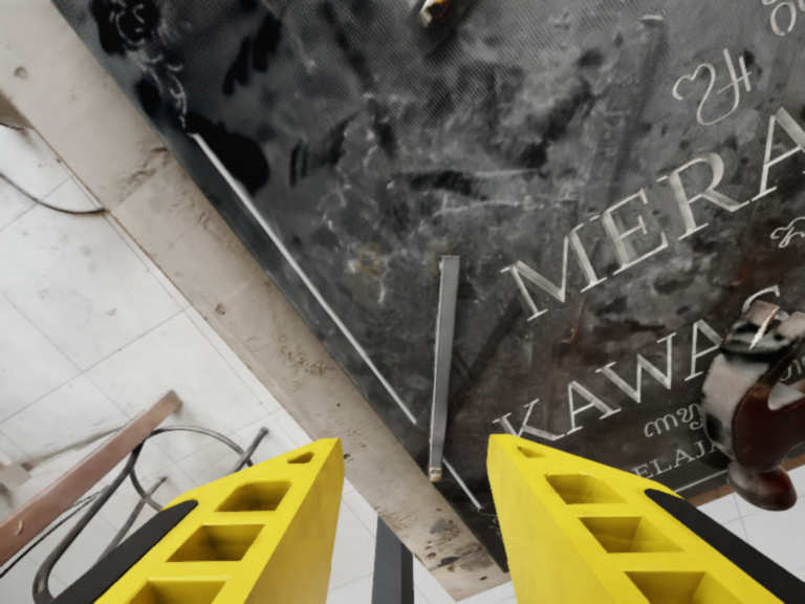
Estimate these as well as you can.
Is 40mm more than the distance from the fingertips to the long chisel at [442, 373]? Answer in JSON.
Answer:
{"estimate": false}
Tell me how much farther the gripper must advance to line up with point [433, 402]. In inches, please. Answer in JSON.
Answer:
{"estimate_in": 3.1}
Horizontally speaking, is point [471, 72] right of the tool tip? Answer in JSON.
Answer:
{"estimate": true}
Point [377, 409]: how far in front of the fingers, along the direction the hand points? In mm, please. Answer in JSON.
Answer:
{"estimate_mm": 80}
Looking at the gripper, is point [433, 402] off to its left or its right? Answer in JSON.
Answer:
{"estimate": "right"}
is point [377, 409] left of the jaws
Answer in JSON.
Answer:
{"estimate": true}
